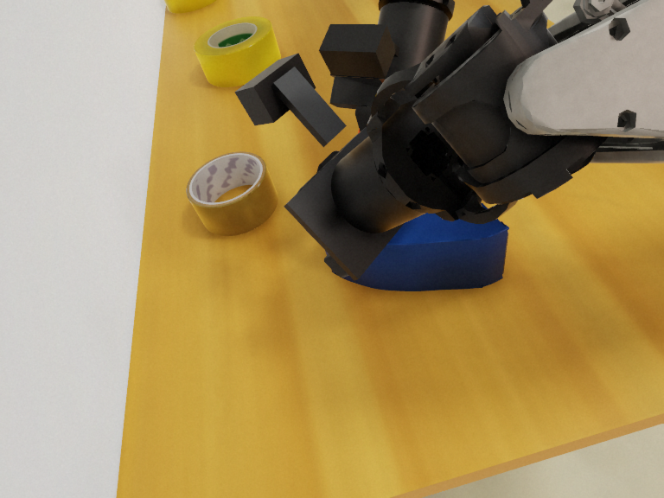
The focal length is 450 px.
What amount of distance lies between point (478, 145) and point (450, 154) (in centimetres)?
6.7

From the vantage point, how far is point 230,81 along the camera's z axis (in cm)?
71.2

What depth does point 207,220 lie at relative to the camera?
1.576 ft

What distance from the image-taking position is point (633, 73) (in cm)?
15.3

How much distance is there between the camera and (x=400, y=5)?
0.353 meters

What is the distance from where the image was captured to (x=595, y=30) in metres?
0.150

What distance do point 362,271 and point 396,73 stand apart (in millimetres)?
124

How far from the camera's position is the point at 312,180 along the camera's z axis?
0.938 feet

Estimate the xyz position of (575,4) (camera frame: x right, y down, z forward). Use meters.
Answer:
(0.087, -0.088, 0.163)

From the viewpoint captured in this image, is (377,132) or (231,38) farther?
(231,38)

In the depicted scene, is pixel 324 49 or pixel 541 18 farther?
pixel 324 49

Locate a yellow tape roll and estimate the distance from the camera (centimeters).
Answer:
(226, 52), 68.2 centimeters

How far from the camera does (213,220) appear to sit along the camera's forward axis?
477mm

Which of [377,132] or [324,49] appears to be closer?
[377,132]

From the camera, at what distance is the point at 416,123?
9.68 inches

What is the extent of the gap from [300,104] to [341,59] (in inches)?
2.14

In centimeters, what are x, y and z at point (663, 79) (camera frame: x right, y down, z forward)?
(11.2, -5.8, 15.4)

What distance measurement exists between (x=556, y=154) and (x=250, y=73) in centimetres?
62.2
